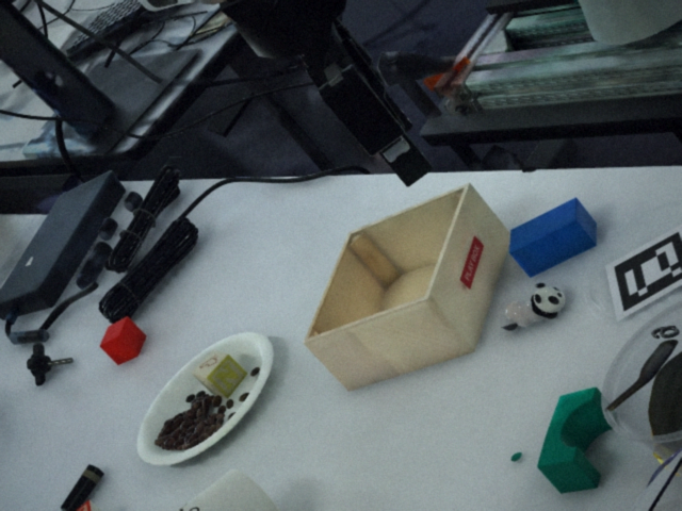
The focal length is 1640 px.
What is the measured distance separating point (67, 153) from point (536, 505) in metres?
1.26

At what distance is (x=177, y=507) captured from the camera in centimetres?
136.8

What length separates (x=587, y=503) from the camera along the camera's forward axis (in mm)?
1044

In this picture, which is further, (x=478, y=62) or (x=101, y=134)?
(x=101, y=134)

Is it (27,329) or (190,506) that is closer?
(190,506)

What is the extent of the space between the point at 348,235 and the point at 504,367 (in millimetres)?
229

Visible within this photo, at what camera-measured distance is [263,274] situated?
1.58 meters

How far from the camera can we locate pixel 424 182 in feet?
4.93

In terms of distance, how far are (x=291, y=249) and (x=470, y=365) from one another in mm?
379

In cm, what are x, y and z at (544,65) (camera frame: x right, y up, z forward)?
(18.1, 17.0, 146.1)

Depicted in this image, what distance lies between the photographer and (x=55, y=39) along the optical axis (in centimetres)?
268.7

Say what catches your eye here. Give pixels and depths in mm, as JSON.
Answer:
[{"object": "blue block", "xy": [539, 246], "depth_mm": 1252}, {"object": "toy panda", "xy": [549, 297], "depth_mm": 1204}, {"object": "black power adapter", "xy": [72, 207], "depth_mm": 1964}, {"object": "red block", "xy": [114, 342], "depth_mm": 1619}, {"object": "light wooden box", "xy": [451, 241], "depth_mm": 1266}, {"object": "green arch block", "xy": [557, 457], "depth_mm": 1045}]

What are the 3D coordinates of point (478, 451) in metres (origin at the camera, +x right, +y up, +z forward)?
(0.097, -0.139, 1.156)

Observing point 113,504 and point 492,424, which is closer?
point 492,424

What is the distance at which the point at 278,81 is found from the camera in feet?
8.24

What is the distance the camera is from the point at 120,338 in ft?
5.29

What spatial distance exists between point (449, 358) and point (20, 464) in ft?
1.81

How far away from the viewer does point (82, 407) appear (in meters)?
1.62
